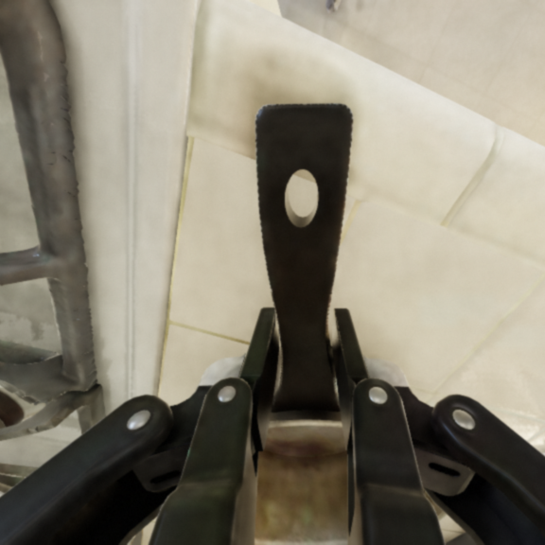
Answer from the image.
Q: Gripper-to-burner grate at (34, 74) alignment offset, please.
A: left 9.7 cm; up 9.5 cm
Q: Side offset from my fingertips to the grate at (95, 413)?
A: left 17.2 cm
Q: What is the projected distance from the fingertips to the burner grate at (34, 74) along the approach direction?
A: about 2.3 cm
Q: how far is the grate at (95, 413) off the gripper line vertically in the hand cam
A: down 11.9 cm
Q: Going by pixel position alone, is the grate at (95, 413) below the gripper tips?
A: yes
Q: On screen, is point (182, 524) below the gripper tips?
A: yes
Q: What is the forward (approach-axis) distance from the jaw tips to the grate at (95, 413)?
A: about 4.1 cm
